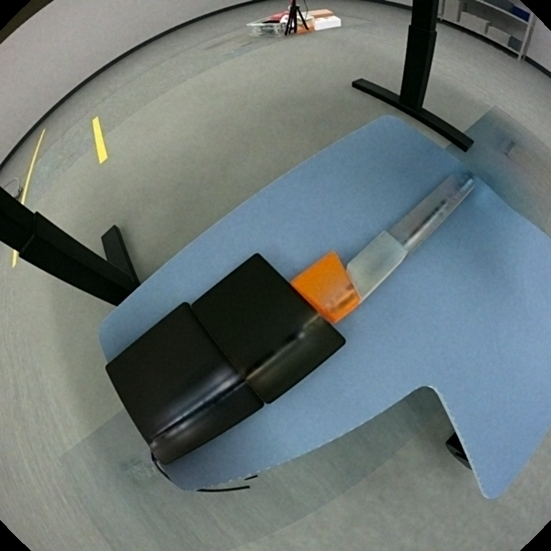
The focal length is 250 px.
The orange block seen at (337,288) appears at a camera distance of 32.3 cm.
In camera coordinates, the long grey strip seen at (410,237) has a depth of 34.4 cm.
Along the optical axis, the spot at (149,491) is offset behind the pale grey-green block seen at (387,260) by 9.3 cm.
